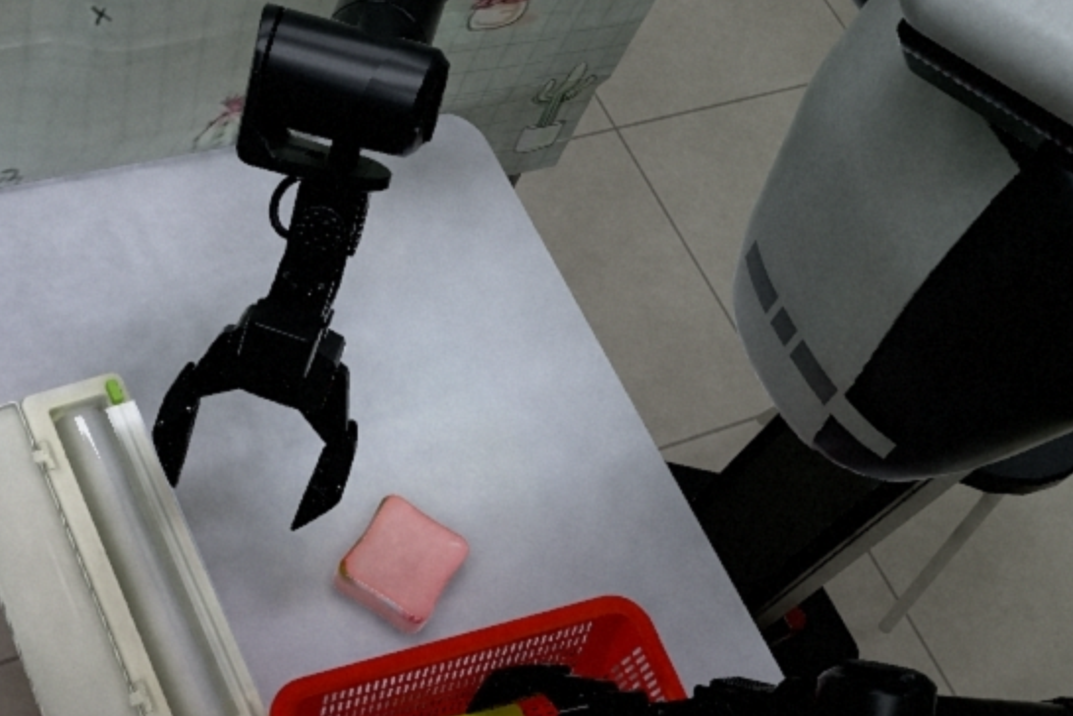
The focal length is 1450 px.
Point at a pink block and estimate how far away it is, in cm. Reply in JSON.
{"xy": [401, 541], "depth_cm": 125.5}
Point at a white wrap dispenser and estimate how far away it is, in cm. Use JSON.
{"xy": [112, 671], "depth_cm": 111.6}
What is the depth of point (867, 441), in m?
1.025
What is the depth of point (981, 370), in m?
0.904
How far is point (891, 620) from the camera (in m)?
2.201
